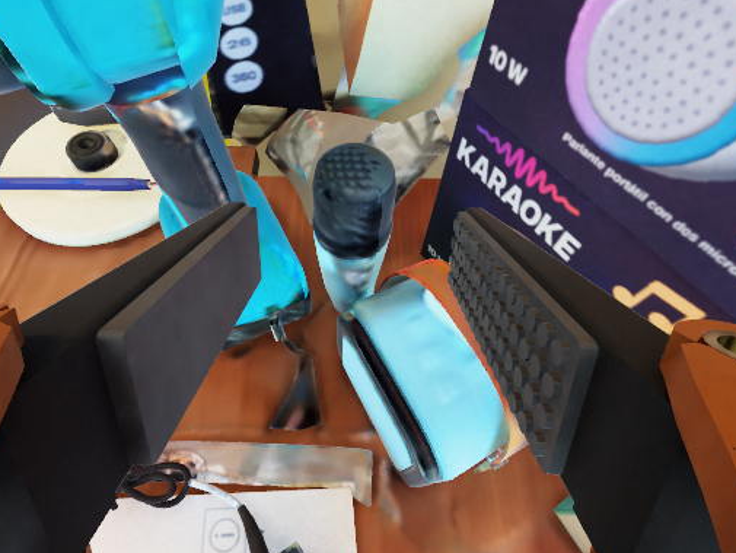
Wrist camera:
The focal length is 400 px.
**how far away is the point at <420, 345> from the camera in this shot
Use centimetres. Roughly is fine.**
17 cm

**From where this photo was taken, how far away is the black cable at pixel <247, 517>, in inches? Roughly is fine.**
8 in

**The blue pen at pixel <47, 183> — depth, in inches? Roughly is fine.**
11 in

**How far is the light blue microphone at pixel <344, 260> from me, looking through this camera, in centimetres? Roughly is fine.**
19 cm

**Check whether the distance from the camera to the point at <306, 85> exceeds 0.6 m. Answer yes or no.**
No

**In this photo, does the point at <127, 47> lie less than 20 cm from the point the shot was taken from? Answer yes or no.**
Yes

